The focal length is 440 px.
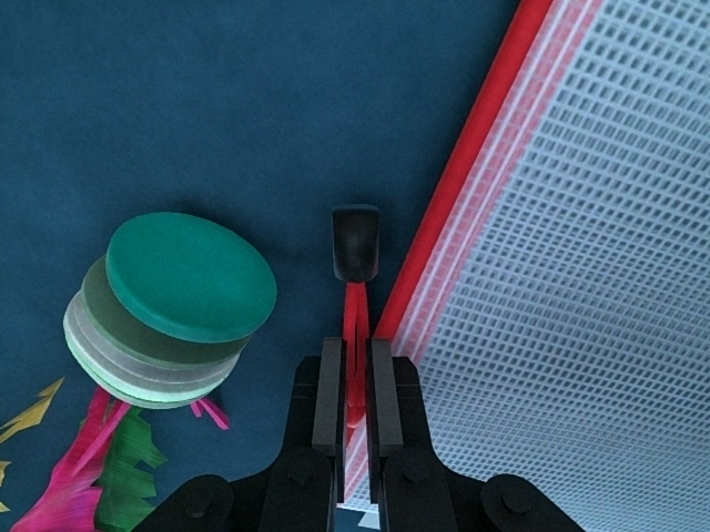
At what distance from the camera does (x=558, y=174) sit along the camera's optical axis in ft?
0.334

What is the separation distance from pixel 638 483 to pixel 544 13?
0.169 meters

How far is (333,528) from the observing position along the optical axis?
0.093 metres

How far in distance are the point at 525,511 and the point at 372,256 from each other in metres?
0.060

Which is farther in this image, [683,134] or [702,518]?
[702,518]

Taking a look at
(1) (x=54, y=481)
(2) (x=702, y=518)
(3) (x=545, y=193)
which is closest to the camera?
(3) (x=545, y=193)

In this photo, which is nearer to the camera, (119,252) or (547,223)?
(119,252)

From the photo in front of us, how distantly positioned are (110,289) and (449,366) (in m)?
0.091

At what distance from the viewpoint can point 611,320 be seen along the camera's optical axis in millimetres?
123

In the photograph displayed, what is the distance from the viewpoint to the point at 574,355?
12.8 centimetres

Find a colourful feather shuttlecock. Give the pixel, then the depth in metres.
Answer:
(203,274), 0.096 metres

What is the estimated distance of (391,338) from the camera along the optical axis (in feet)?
0.401

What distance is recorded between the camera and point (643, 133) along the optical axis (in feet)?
0.318

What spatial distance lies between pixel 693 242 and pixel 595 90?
0.051 meters

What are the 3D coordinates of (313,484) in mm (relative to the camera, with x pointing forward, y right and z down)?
(83, -8, 42)

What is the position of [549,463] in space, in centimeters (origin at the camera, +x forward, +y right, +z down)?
(15.4, 6.9, 7.0)

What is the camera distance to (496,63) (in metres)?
0.089

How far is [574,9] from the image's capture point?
0.084 m
